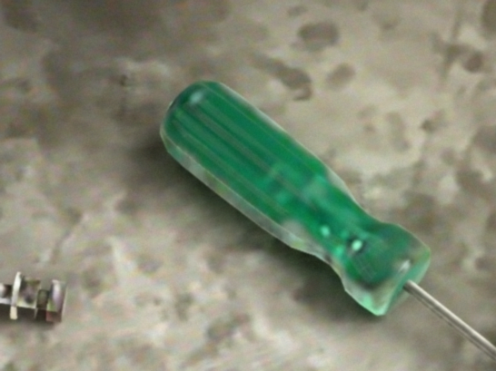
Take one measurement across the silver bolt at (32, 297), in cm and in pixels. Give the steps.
Actual size ≈ 1.2 cm
Edges: (31, 318), (34, 277)
Size in pixels = √((34 − 31)² + (318 − 277)²) = 41 px
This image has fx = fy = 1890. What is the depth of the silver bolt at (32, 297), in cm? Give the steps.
Depth = focal length × actual size ÷ size in pixels = 1890 × 1.2 ÷ 41 = 55.3 cm
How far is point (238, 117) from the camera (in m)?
0.58
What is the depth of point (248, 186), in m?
0.58
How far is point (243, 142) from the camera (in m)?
0.58
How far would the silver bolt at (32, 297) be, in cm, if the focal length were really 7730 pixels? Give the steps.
Depth = focal length × actual size ÷ size in pixels = 7730 × 1.2 ÷ 41 = 226.2 cm
